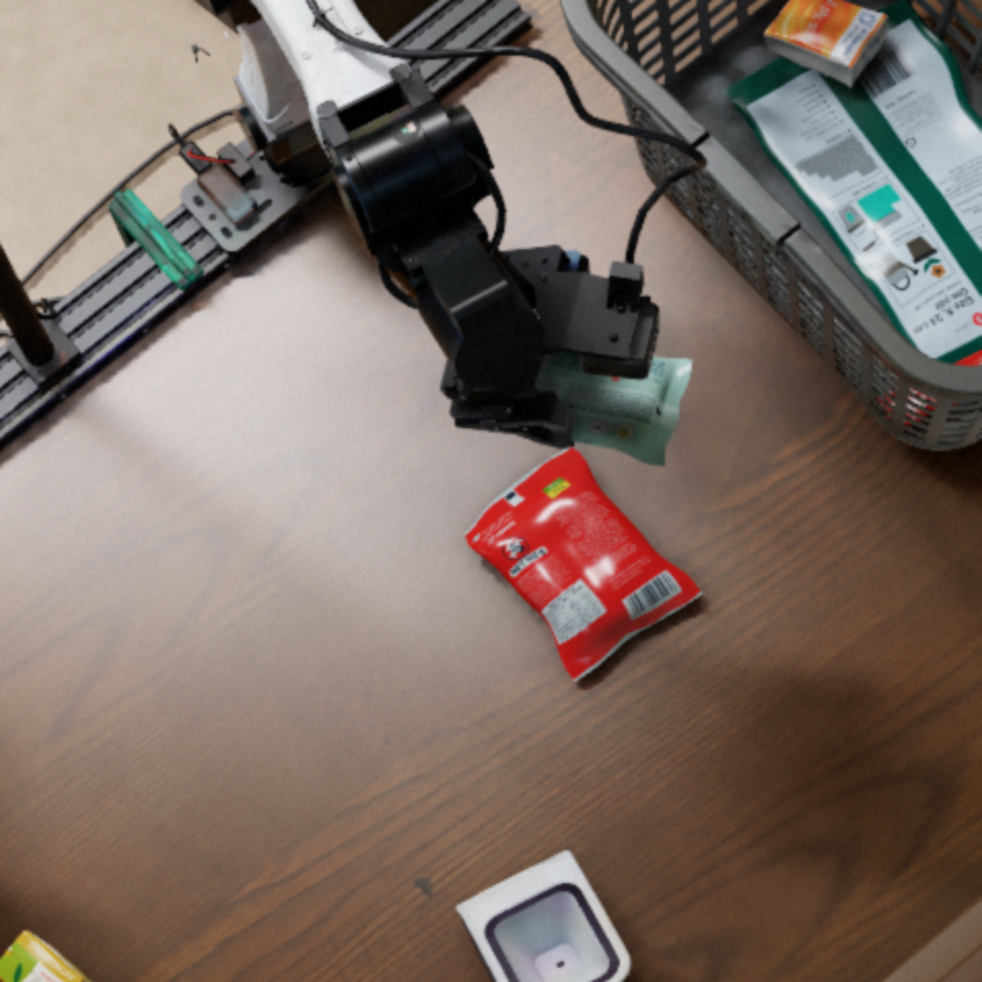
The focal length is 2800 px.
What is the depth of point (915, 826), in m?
1.96
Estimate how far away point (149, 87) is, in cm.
305.8
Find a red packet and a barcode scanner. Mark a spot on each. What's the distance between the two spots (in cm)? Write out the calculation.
Red packet: pixel (600, 558), depth ≈ 202.6 cm
Barcode scanner: pixel (536, 974), depth ≈ 192.7 cm
Offset across the image ≈ 29.2 cm
Depth offset = 202.6 - 192.7 = 9.9 cm
Straight-line distance = sqrt(offset across the image^2 + depth offset^2) = sqrt(29.2^2 + 9.9^2) = 30.8 cm
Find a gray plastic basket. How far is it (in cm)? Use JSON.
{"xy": [752, 192], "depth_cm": 182.4}
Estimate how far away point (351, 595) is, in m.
2.08
